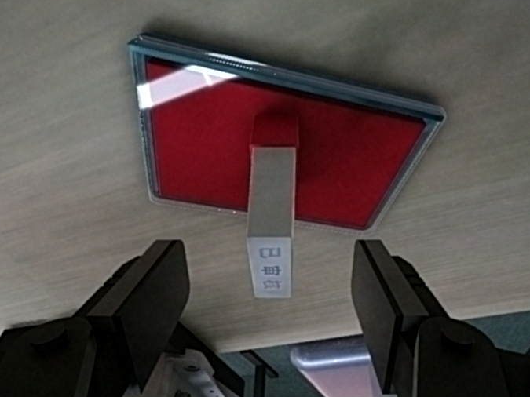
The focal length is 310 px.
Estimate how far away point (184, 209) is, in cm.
18.3
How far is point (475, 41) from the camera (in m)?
0.117
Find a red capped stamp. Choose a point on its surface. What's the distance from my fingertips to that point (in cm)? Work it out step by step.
Where the fingertips would meet: pixel (268, 272), depth ≈ 9.6 cm
Red capped stamp: pixel (273, 179), depth ≈ 10.2 cm
Ahead = object depth − fingertip depth = 10.2 − 9.6 = 0.6 cm
Right of the fingertips ≈ 0.1 cm
Down from the fingertips ≈ -2.9 cm
Straight-line distance = √(ahead² + right² + down²) = √(0.6² + 0.1² + (-2.9)²) = 3.0 cm
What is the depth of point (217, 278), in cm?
23.5
